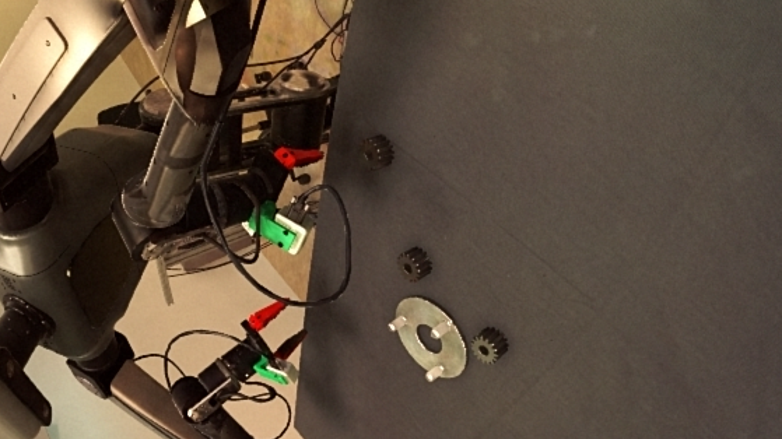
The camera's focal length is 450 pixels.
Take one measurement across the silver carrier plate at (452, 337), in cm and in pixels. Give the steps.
Actual span ~ 13.7 cm
Opposite edges: (403, 299), (460, 374)
Span in pixels = sqrt((460 - 403)**2 + (374 - 299)**2) = 94 px
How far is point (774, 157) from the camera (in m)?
0.257
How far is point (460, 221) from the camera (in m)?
0.525
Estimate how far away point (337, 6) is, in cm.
189.7
